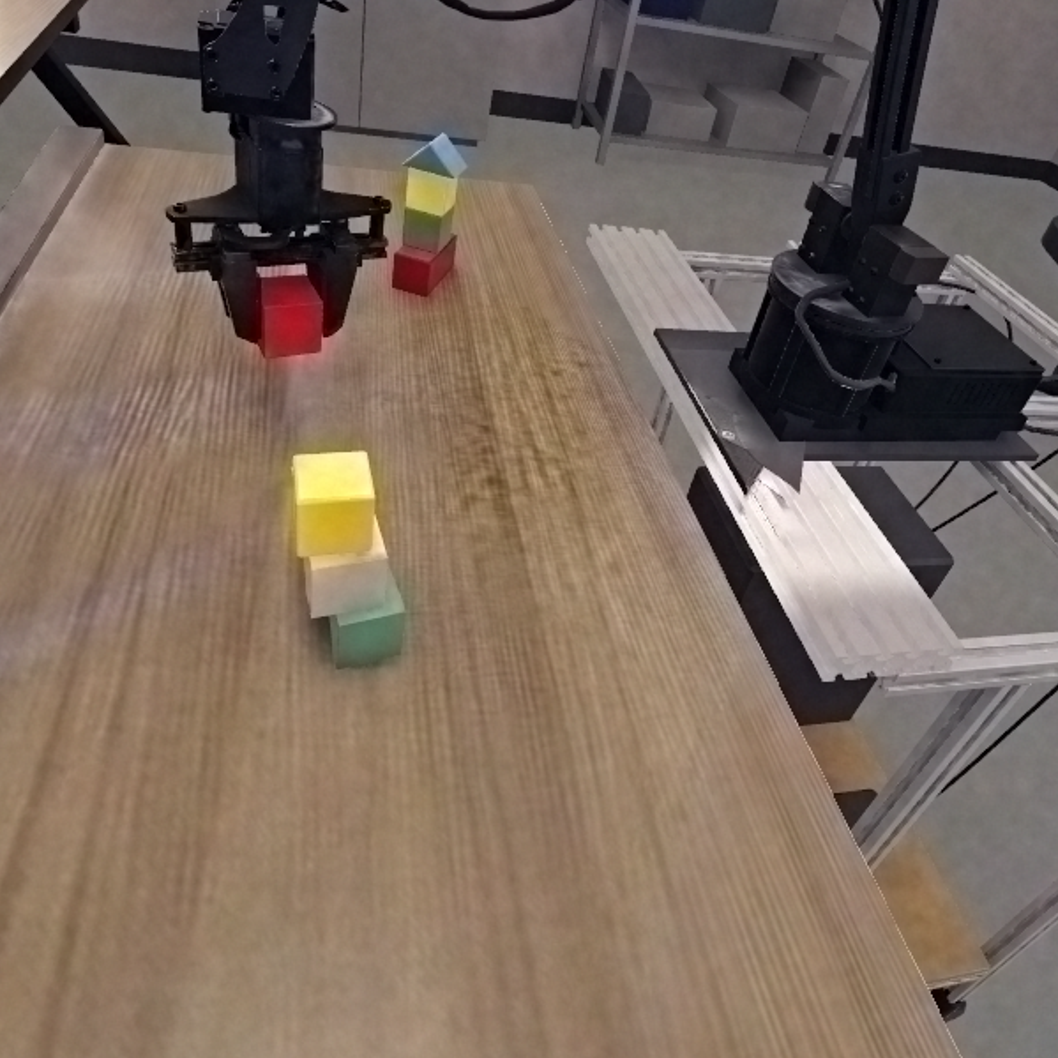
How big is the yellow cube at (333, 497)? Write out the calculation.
Actual size ~ 4.0 cm
Endpoints: (331, 454), (336, 554)
Size in the image = sqrt((336 - 331)**2 + (554 - 454)**2) = 100 px
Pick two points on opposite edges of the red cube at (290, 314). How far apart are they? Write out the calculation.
Actual size ~ 4.1 cm
Endpoints: (290, 275), (290, 356)
Size in the image = 356 - 275 = 81 px
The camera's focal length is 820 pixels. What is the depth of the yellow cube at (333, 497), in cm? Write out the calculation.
Distance = focal length * actual size / size in the image = 820 * 4.0 / 100 = 32.8 cm
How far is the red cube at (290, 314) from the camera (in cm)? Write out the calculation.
Distance = focal length * actual size / size in the image = 820 * 4.1 / 81 = 41.5 cm
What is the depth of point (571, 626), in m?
0.399
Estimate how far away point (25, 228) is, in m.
0.584
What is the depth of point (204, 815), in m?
0.298
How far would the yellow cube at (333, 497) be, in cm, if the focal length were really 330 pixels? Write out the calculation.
Distance = focal length * actual size / size in the image = 330 * 4.0 / 100 = 13.2 cm
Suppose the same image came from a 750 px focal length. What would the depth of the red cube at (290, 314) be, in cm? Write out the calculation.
Distance = focal length * actual size / size in the image = 750 * 4.1 / 81 = 38.0 cm
